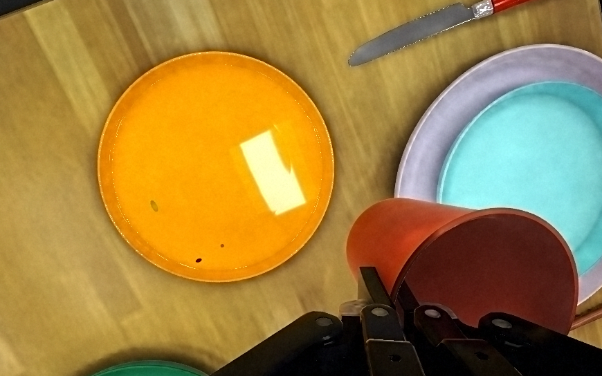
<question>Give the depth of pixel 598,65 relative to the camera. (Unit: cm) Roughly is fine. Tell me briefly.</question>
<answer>Maybe 33 cm.</answer>
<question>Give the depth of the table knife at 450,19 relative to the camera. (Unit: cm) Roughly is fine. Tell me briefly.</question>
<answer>Maybe 31 cm.</answer>
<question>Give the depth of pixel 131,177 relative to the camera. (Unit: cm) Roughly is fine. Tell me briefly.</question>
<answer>Maybe 29 cm.</answer>
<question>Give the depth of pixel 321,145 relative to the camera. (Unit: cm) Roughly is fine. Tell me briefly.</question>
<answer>Maybe 31 cm.</answer>
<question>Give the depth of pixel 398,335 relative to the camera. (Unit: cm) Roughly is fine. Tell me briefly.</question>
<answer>Maybe 11 cm.</answer>
